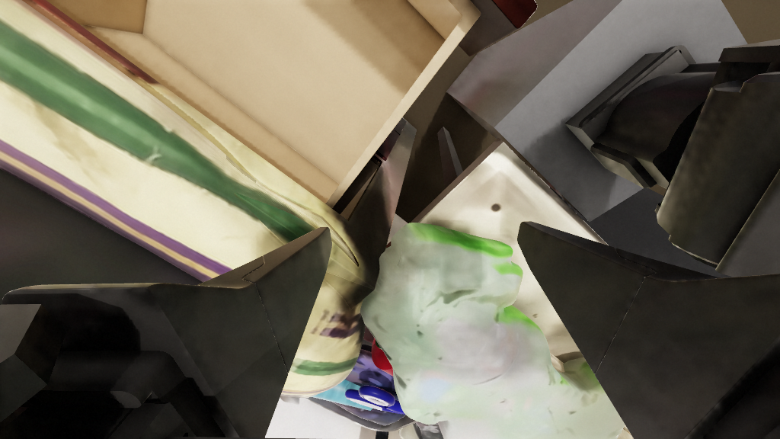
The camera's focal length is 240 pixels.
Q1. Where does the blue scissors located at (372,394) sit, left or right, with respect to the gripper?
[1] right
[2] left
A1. 2

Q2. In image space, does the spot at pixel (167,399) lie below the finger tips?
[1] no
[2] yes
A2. 2

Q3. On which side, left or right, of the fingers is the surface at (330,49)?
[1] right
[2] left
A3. 2

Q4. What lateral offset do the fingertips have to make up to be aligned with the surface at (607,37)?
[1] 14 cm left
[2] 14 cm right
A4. 2

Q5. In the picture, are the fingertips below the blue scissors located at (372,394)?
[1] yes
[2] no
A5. 2

